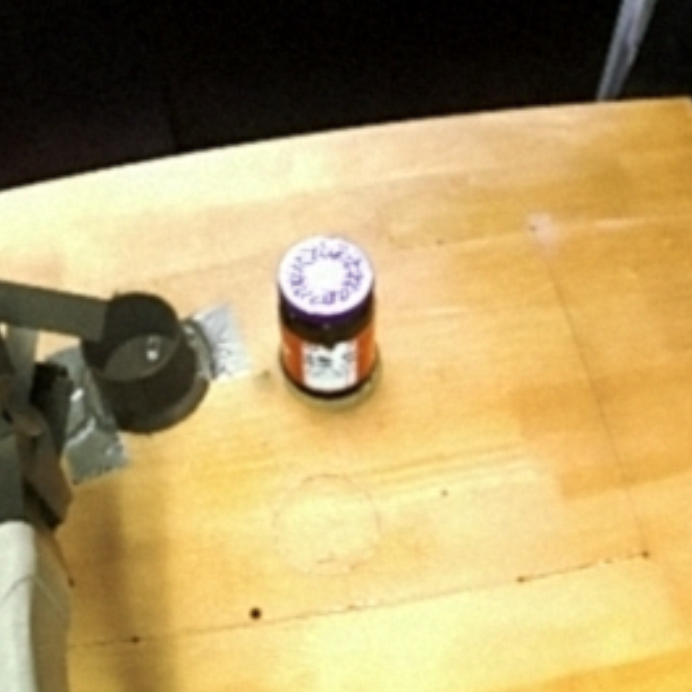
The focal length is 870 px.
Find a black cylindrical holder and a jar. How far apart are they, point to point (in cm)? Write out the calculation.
Black cylindrical holder: at (134, 381), depth ≈ 63.7 cm
Jar: at (313, 347), depth ≈ 59.8 cm
Offset across the image ≈ 13.0 cm
Depth offset = 63.7 − 59.8 = 3.9 cm
Straight-line distance = √(offset across the image² + depth offset²) = √(13.0² + 3.9²) = 13.6 cm
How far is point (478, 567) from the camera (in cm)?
61.3
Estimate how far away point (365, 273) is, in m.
0.571
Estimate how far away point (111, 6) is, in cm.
86.2
